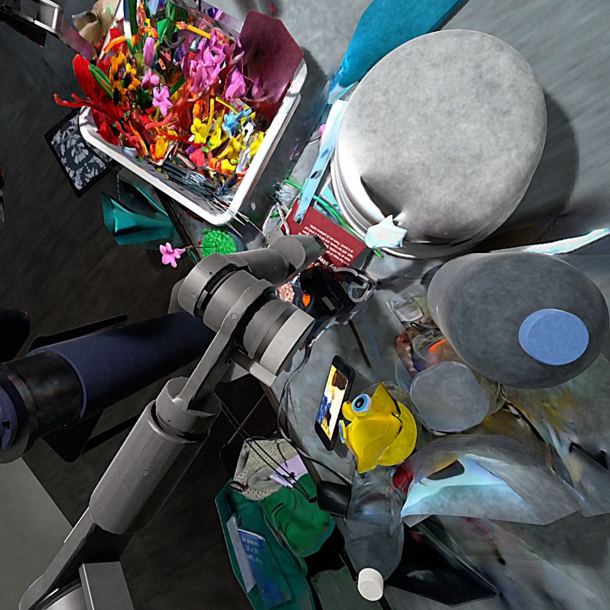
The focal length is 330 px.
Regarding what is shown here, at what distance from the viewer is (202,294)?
25.3 cm

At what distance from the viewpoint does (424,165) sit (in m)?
0.456

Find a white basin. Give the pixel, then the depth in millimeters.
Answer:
[480, 131], 434 millimeters

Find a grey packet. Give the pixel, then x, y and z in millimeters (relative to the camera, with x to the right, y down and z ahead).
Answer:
(524, 482), at (314, 254, 472)

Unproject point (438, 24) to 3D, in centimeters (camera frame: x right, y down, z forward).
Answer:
(21.2, -44.7, 52.6)

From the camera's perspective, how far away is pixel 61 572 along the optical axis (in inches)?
11.16

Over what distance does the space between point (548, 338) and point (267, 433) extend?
0.939 metres

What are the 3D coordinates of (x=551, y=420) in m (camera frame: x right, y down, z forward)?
(0.367, 0.172, 0.491)

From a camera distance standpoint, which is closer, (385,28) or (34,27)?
(34,27)

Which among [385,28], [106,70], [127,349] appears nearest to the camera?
[385,28]

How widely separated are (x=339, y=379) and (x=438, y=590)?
466mm

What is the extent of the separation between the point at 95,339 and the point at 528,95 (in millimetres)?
899

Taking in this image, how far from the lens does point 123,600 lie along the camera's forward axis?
0.284m

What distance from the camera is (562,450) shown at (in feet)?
1.597

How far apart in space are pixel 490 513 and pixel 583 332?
303mm

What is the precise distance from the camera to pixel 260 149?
1.830 feet

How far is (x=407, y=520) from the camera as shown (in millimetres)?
494

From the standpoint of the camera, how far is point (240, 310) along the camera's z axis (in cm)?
24.5

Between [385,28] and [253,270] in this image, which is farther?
[385,28]
